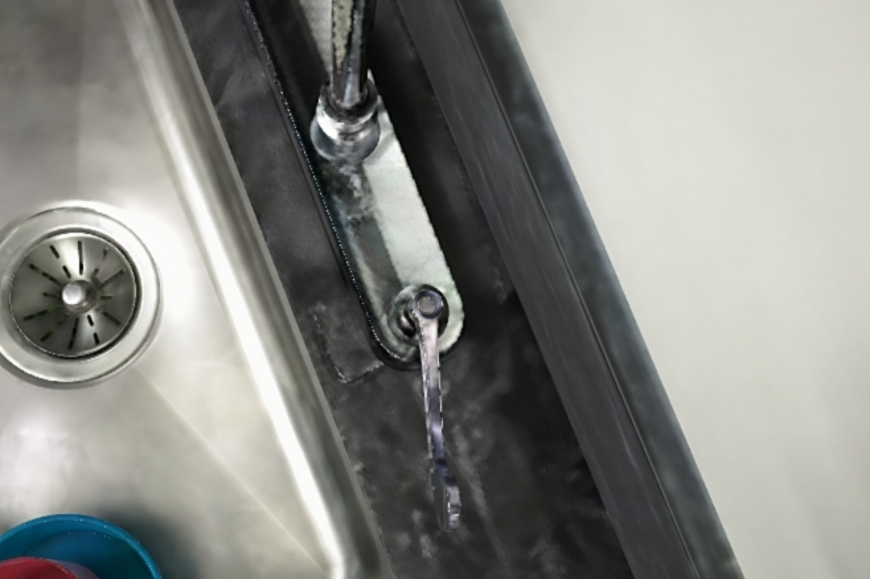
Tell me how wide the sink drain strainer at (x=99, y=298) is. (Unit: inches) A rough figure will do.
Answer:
3
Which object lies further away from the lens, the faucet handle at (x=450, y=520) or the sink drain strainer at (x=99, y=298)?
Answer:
sink drain strainer
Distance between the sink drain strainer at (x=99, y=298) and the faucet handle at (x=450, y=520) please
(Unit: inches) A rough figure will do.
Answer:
14
